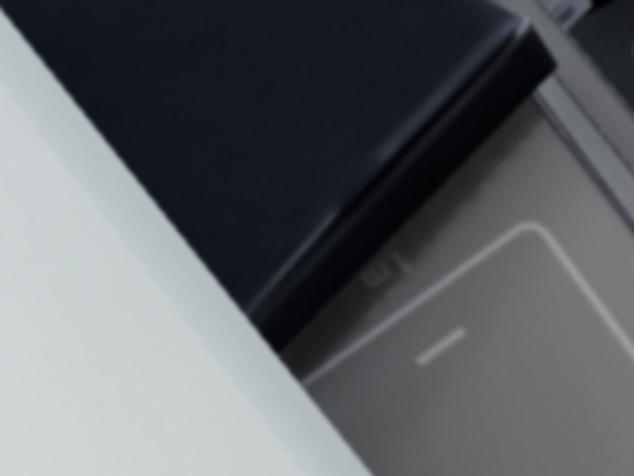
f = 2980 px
How far off is the spot at pixel 464,272 from whoever took this picture? Use a full sentence.
The estimated depth of the spot at pixel 464,272 from the camera is 62.9cm.
If I'm looking through this camera, how far away is the spot at pixel 632,127? Use a full sentence.
The spot at pixel 632,127 sits 68.3cm from the camera.
Given 80cm, is the spot at pixel 206,159 nearer the camera than that?
Yes
camera to the spot at pixel 127,67 distance pls
Use a full sentence.
Along the camera's viewing axis, the spot at pixel 127,67 is 64.6cm out.
Give me the range from the camera to the spot at pixel 380,393. Use a full sentence.
The camera sees the spot at pixel 380,393 at a depth of 62.6cm.
What's the depth of the spot at pixel 532,198 in this frame? Use a full sentence.
The range from the camera to the spot at pixel 532,198 is 62.9cm.
